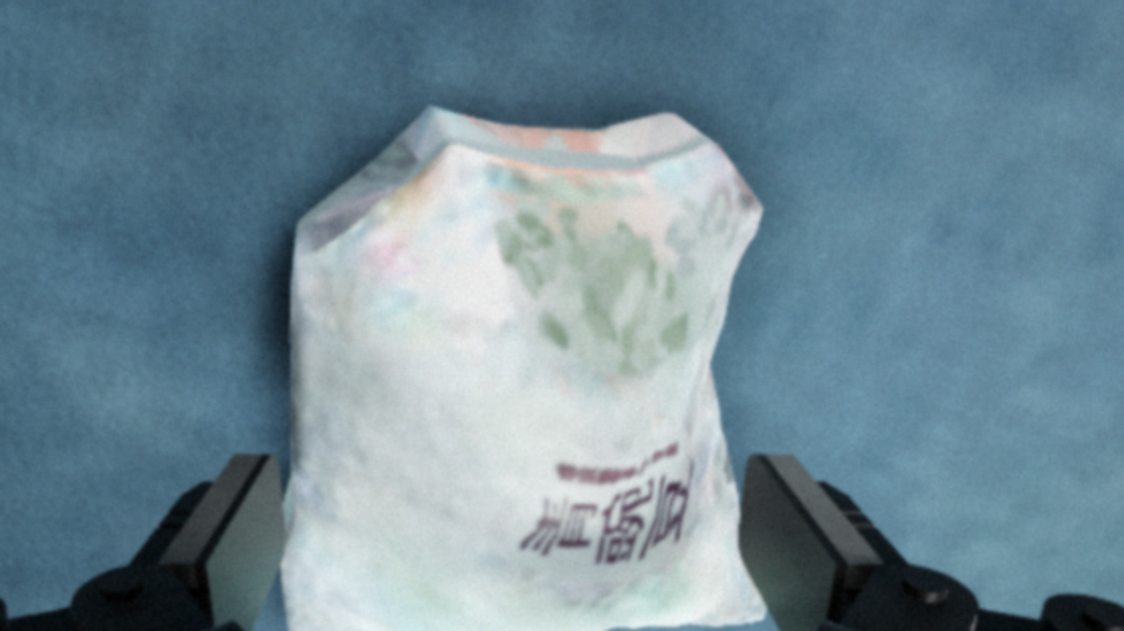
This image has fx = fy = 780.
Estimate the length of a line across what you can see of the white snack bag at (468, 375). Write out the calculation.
Real span ≈ 8.2 cm
Edge pixels: (290, 375), (712, 375)
Apparent span = 712 − 290 = 422 px
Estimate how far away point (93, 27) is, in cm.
15.6
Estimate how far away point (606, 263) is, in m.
0.131
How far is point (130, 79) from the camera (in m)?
0.159
